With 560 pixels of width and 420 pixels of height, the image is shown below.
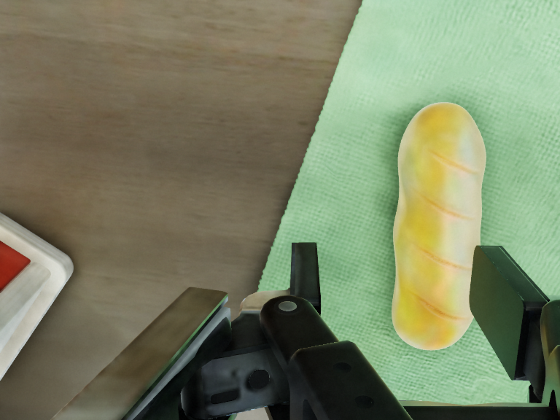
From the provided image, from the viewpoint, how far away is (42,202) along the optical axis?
0.229 metres

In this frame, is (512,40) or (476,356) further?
(476,356)

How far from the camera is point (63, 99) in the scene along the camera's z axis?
0.697 ft

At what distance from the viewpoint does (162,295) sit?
243mm

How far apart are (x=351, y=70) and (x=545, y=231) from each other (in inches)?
4.01

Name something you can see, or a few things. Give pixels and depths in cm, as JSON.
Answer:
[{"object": "wooden box", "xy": [33, 303], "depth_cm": 23.6}, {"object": "yellow toy bread", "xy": [429, 263], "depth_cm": 20.0}]

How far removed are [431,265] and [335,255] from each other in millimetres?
44

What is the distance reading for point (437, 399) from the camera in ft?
0.831

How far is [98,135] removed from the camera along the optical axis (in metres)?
0.217

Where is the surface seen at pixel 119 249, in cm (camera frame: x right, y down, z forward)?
(-6.9, 1.7, 23.5)

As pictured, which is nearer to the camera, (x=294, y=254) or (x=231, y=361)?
(x=231, y=361)

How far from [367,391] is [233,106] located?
145 mm

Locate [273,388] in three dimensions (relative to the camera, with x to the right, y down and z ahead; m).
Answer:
(-0.001, 0.039, 0.120)

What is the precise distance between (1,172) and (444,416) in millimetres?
201

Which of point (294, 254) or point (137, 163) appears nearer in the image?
point (294, 254)

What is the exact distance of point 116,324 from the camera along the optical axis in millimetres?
249

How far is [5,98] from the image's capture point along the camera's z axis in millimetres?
213

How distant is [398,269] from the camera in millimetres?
215
